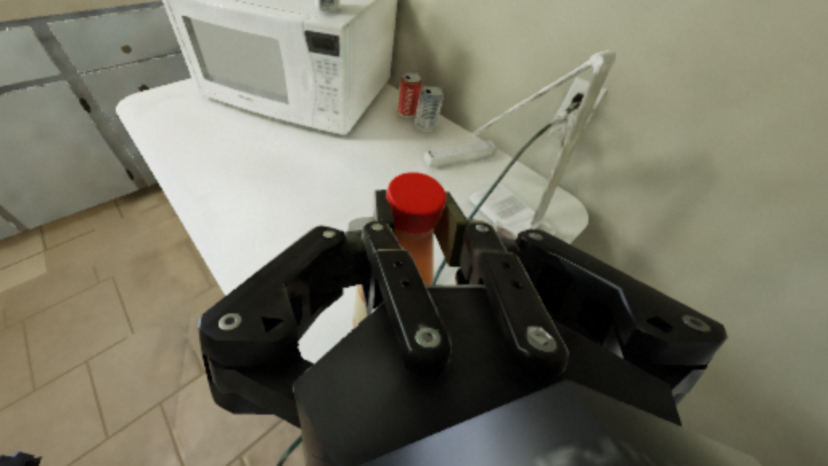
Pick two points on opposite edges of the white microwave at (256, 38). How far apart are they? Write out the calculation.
True size ≈ 62.2 cm
Endpoints: (173, 27), (392, 58)
Size in the image = √((392 − 173)² + (58 − 27)²) = 221 px
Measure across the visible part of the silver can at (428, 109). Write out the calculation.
True size ≈ 13.0 cm
Endpoints: (424, 131), (433, 85)
Size in the image = √((433 − 424)² + (131 − 85)²) = 47 px
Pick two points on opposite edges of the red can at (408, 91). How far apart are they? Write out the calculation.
True size ≈ 12.5 cm
Endpoints: (404, 115), (413, 72)
Size in the image = √((413 − 404)² + (115 − 72)²) = 44 px
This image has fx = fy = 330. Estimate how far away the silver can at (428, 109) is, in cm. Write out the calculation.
Depth = focal length × true size ÷ size in the image = 330 × 13.0 ÷ 47 = 91.3 cm
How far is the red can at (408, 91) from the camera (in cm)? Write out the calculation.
Depth = focal length × true size ÷ size in the image = 330 × 12.5 ÷ 44 = 93.8 cm
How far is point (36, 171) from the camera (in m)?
1.340
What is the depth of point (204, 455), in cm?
103.0
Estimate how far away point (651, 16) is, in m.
0.587
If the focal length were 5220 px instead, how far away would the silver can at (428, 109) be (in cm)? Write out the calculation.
Depth = focal length × true size ÷ size in the image = 5220 × 13.0 ÷ 47 = 1443.8 cm
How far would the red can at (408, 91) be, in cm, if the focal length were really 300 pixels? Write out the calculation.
Depth = focal length × true size ÷ size in the image = 300 × 12.5 ÷ 44 = 85.2 cm
